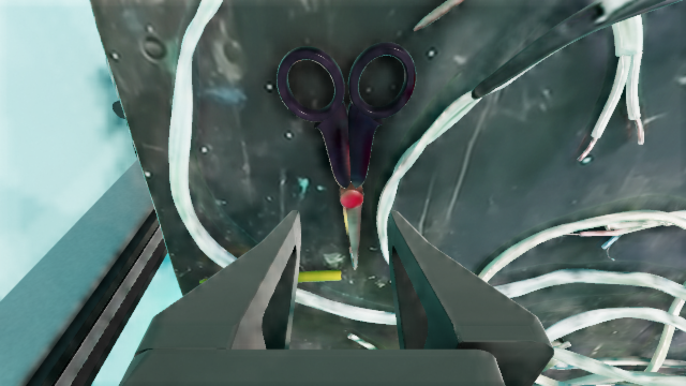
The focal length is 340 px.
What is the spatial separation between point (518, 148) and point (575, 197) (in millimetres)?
51

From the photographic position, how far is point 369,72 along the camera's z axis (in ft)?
0.493

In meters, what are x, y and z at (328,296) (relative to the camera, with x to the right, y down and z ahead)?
(-0.010, 0.074, 0.244)

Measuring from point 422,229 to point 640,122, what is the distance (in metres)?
0.114

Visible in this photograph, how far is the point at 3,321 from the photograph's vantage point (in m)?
0.407

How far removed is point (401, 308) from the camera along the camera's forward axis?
0.403ft

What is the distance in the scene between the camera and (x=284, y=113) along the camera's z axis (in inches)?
6.38

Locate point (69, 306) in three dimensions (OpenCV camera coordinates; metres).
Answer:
(-0.342, 0.141, 0.428)

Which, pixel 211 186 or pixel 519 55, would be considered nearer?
pixel 519 55

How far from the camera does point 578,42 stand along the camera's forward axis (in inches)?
5.58

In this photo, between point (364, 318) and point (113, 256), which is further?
point (113, 256)

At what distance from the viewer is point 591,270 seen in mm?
219

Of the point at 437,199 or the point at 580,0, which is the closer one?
the point at 580,0

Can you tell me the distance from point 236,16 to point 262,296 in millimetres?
112

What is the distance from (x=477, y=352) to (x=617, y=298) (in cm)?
24.8

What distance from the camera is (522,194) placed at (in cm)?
18.8

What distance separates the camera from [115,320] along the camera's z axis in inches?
19.67
